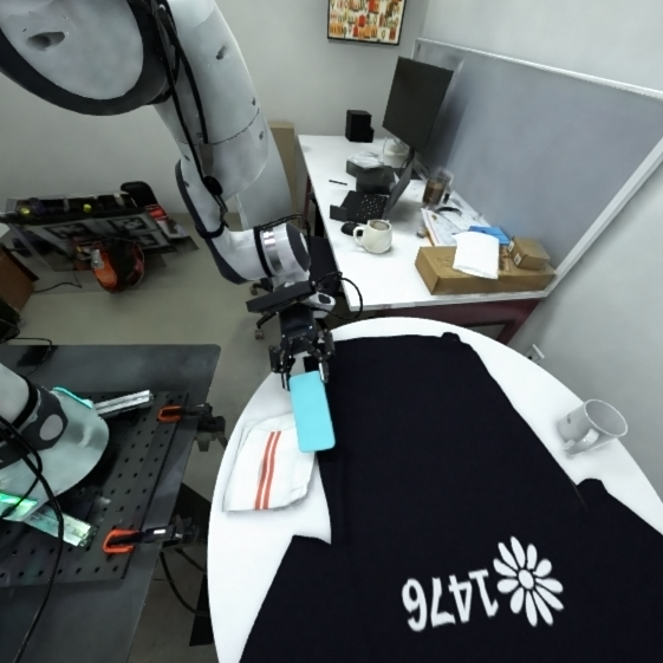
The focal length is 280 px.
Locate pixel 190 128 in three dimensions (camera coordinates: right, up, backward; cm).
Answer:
(-14.6, 21.4, -29.4)

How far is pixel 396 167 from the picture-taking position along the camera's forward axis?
1739mm

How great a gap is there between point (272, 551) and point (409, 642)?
24.5cm

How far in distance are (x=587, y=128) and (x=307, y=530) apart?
131.1 centimetres

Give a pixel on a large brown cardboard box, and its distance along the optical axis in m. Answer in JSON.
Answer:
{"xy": [448, 284], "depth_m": 0.911}

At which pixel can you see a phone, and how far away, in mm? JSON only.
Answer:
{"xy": [314, 428], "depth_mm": 517}

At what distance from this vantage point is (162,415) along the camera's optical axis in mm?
576

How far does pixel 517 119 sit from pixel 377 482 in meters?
1.390

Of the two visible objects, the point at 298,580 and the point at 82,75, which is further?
the point at 298,580

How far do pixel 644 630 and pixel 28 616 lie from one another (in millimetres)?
923

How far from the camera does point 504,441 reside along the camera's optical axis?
622mm

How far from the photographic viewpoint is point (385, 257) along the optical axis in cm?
108.4

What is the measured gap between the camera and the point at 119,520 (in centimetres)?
47.2

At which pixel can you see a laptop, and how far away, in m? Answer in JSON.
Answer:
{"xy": [357, 203], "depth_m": 1.341}

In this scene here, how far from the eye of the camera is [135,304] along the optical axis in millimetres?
1866

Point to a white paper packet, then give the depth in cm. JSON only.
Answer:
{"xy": [474, 257], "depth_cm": 93.5}

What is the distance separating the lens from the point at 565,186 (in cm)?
88.8

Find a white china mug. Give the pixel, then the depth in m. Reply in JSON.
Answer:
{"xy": [585, 427], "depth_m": 0.576}

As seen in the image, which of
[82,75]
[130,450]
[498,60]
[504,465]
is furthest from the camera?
[498,60]

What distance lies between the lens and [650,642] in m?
0.426

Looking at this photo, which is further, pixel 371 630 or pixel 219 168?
pixel 371 630

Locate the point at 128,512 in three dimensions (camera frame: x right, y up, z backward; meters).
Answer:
(-0.334, -0.298, -0.479)

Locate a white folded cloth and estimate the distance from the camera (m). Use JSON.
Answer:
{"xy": [273, 468], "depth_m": 0.548}
